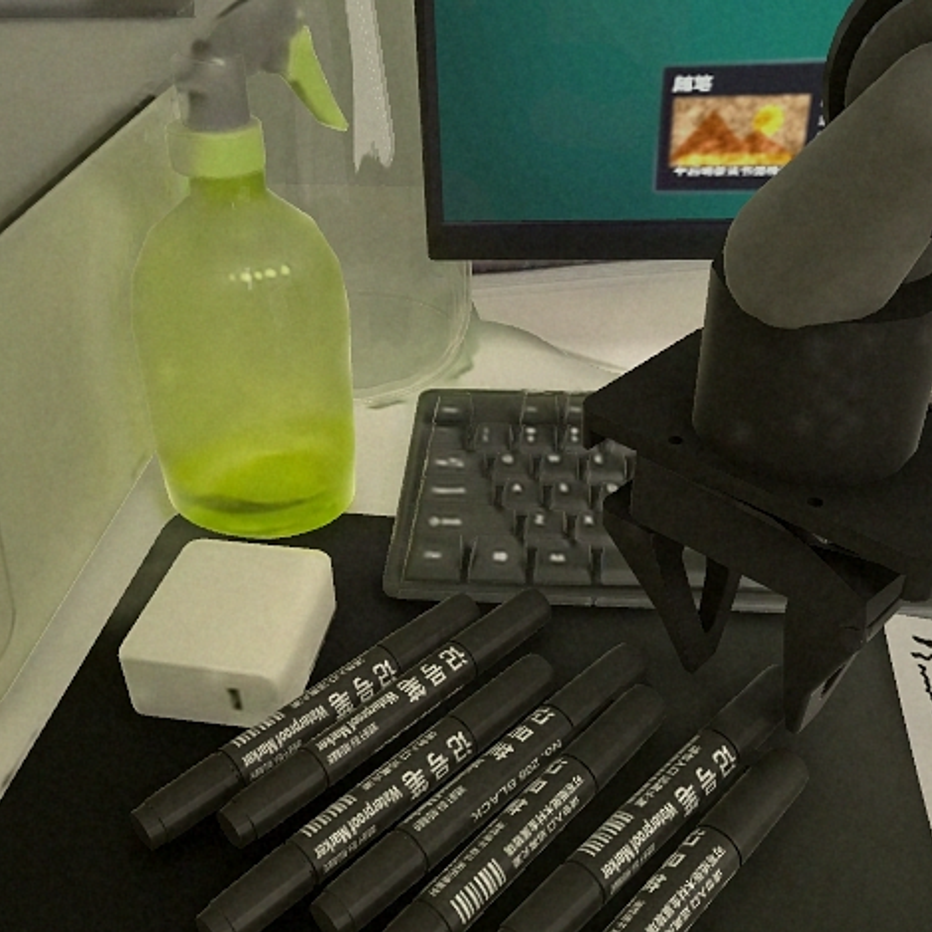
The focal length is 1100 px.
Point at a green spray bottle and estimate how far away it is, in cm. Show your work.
Location: (258, 425)
Edge pixels: (221, 178), (270, 539)
Apparent size = sqrt((270 - 221)**2 + (539 - 178)**2) = 364 px
Physical size ~ 13.8 cm
Distance from the camera = focal length * physical size / apparent size = 1100 * 13.8 / 364 = 41.7 cm
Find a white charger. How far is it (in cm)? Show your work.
Location: (191, 659)
Edge pixels: (136, 622), (323, 643)
Apparent size = sqrt((323 - 136)**2 + (643 - 622)**2) = 188 px
Physical size ~ 6.5 cm
Distance from the camera = focal length * physical size / apparent size = 1100 * 6.5 / 188 = 38.0 cm
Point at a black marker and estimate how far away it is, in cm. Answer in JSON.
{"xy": [689, 899], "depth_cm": 29.1}
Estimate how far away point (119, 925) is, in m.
0.31
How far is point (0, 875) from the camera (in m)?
0.32
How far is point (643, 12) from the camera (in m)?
0.40
